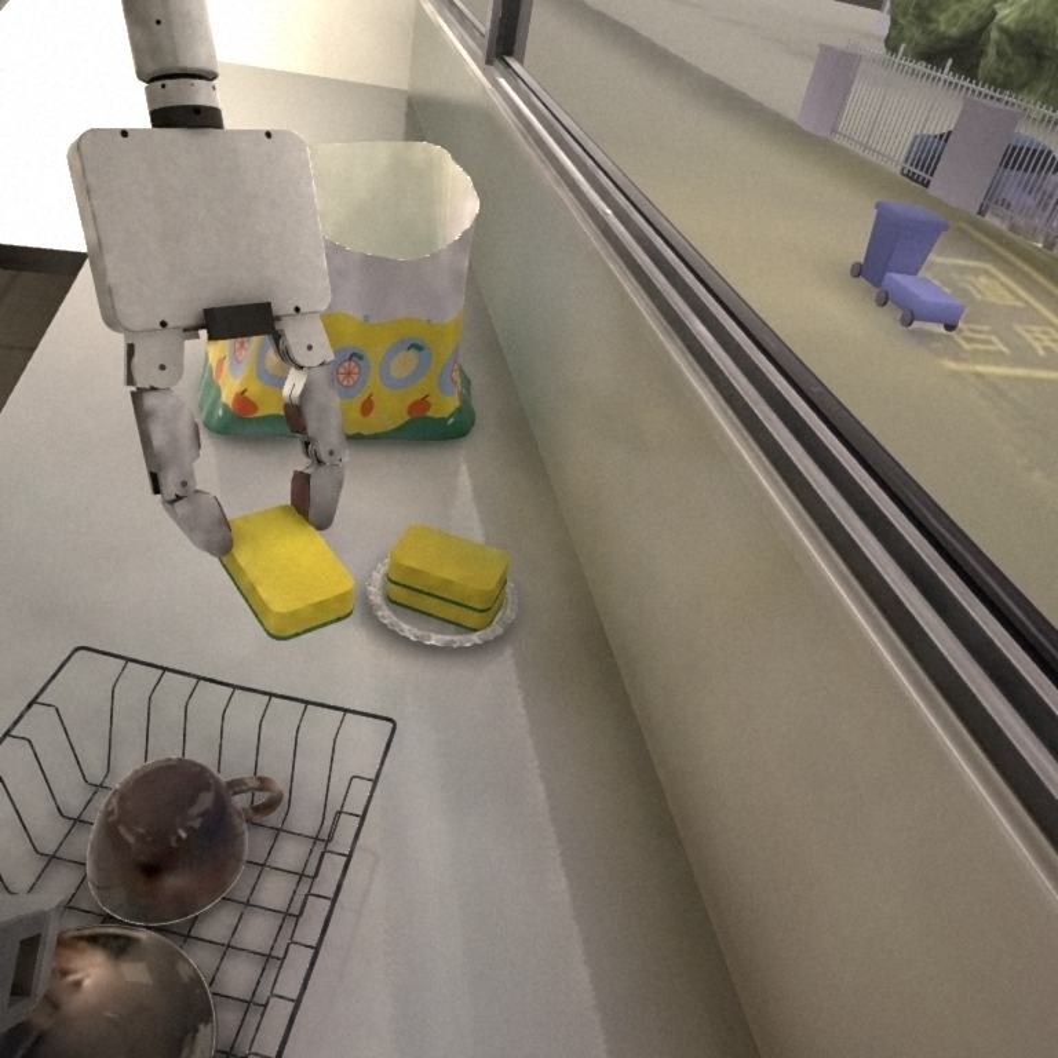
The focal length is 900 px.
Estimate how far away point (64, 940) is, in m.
0.558
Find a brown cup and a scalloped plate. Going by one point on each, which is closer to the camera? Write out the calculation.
Brown cup: at (190, 843), depth ≈ 58.2 cm
Scalloped plate: at (396, 620), depth ≈ 85.4 cm
Comparison: 58.2 < 85.4
Answer: brown cup
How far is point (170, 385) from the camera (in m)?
0.614
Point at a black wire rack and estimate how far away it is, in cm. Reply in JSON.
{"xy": [316, 949], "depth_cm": 52.1}
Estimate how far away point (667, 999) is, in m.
0.626
